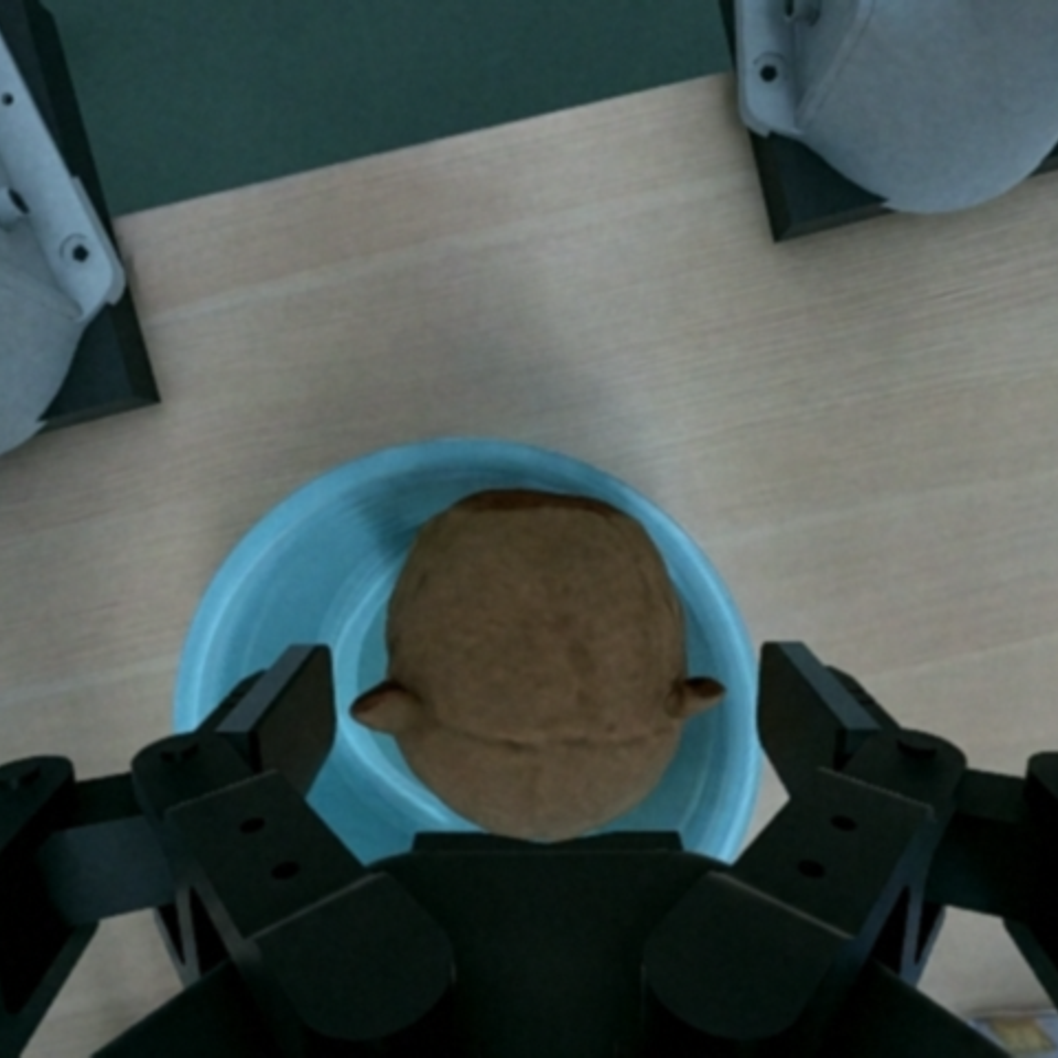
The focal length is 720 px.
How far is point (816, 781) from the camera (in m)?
0.082
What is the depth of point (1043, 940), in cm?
9.1
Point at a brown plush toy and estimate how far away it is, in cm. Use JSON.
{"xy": [530, 666], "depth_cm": 19.2}
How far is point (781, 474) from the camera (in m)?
0.381
